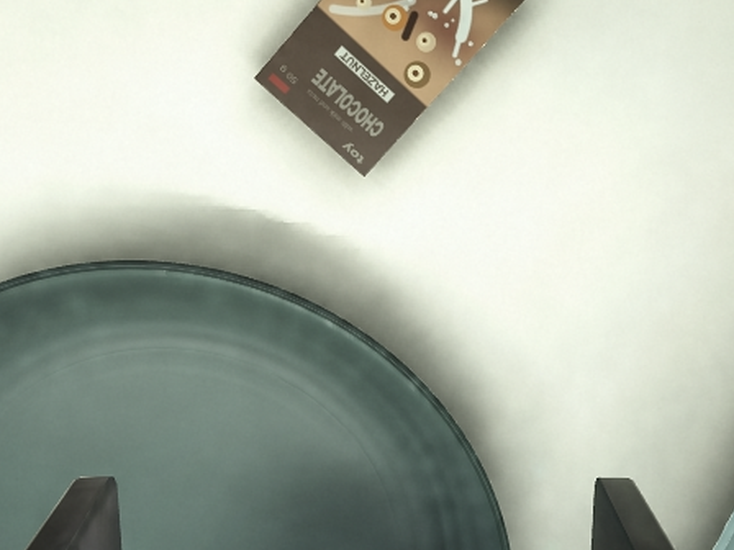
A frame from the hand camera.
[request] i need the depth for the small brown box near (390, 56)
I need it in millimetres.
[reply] Approx. 310 millimeters.
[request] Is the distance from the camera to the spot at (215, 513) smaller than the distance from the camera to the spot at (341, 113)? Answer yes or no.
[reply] No.
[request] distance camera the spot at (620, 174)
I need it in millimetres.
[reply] Approx. 335 millimeters.
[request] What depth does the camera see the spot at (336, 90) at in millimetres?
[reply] Approx. 313 millimeters.
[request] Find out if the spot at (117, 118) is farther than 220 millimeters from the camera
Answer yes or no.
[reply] Yes.
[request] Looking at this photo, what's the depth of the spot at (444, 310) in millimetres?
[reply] Approx. 349 millimeters.
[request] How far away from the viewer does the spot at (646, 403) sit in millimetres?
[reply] Approx. 356 millimeters.
